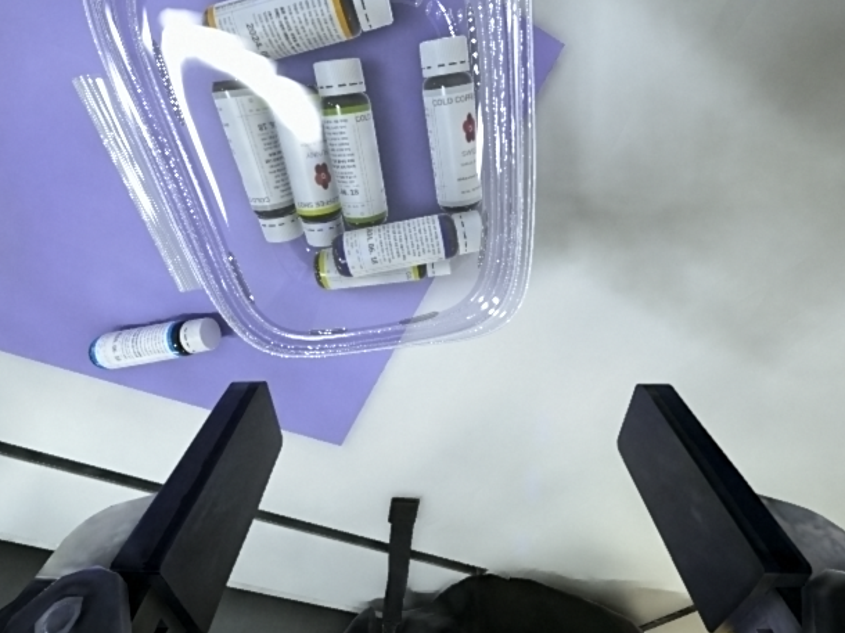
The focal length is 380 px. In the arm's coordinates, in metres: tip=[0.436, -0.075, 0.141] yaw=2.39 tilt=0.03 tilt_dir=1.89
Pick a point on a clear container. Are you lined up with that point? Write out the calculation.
Clear container: pixel (280, 36)
Where the gripper would land: (437, 249)
Gap right in the image ≈ -0.054 m
Gap up in the image ≈ 0.080 m
Image right, in the arm's axes = (cos(yaw), sin(yaw)) = (cos(2.39), sin(2.39)) = (-0.731, 0.683)
Image up, in the arm's axes = (-sin(yaw), cos(yaw)) = (-0.683, -0.731)
Move = gap right × image right + gap up × image up = -0.054 × (-0.731, 0.683) + 0.080 × (-0.683, -0.731) = (-0.015, -0.095) m
Goal = tip + move = (0.436, -0.075) + (-0.015, -0.095) = (0.421, -0.170) m
Distance to move = √((-0.015)² + (-0.095)²) = 0.096 m
Lined up (within 0.02 m)? 0.096 ≥ 0.02, so no
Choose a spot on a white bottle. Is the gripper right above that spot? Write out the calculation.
White bottle: pixel (112, 345)
Where the gripper would land: (437, 249)
Gap right in the image ≈ -0.207 m
Gap up in the image ≈ -0.084 m
Image right, in the arm's axes = (cos(yaw), sin(yaw)) = (cos(2.39), sin(2.39)) = (-0.731, 0.683)
Image up, in the arm's axes = (-sin(yaw), cos(yaw)) = (-0.683, -0.731)
Move = gap right × image right + gap up × image up = -0.207 × (-0.731, 0.683) + (-0.084) × (-0.683, -0.731) = (0.209, -0.080) m
Goal = tip + move = (0.436, -0.075) + (0.209, -0.080) = (0.645, -0.155) m
Distance to move = √(0.209² + (-0.080)²) = 0.224 m
Lined up (within 0.02 m)? 0.224 ≥ 0.02, so no
